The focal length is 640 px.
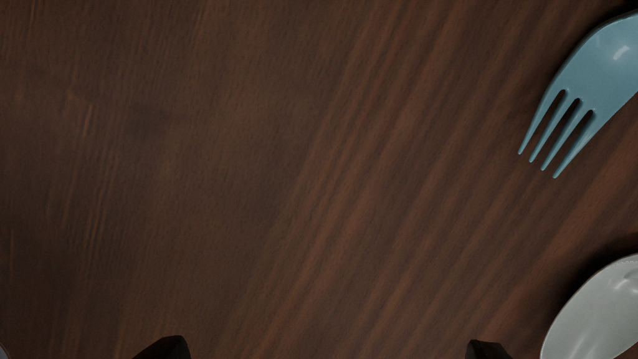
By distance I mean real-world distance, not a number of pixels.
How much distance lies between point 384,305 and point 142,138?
0.360 ft

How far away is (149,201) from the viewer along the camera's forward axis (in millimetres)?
222

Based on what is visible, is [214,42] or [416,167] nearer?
[214,42]

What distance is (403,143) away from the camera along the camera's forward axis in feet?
0.691

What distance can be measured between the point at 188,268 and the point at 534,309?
133mm

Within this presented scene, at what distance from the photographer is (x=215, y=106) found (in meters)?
0.204

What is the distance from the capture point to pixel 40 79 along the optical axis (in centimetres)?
20.0

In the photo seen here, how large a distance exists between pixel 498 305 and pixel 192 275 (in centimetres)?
11.7

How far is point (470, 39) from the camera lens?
0.193m

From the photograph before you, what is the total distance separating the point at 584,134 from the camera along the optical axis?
200mm

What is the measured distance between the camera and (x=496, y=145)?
0.211 meters

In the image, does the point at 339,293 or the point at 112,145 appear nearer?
the point at 112,145

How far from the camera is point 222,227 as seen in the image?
228 mm

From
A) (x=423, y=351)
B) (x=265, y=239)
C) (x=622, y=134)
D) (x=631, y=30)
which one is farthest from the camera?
(x=423, y=351)

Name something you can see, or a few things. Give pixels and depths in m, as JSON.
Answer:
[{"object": "light blue fork", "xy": [609, 68], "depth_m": 0.194}]

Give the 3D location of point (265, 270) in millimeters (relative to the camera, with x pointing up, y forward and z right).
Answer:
(-34, 238, -20)

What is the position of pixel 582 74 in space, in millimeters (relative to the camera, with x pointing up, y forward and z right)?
(32, 194, 80)
